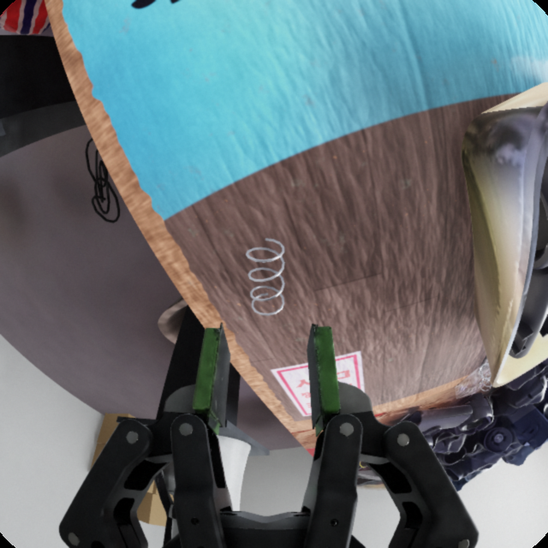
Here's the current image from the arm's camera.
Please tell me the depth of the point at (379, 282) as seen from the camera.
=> 160 millimetres
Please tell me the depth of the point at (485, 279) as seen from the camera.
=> 130 millimetres
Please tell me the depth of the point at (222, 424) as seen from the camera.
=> 88 millimetres
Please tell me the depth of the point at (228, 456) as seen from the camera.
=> 343 millimetres
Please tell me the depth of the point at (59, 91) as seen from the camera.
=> 183 millimetres
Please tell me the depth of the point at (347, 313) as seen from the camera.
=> 178 millimetres
